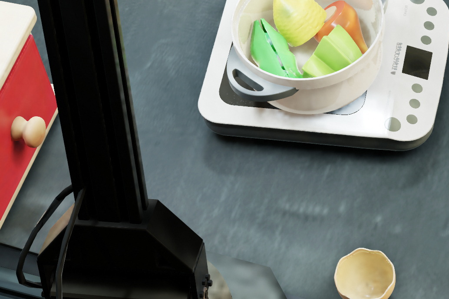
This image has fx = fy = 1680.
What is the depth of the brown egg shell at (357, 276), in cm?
118.4
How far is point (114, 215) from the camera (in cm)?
100.9
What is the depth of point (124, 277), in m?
1.05
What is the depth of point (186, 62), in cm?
135.9
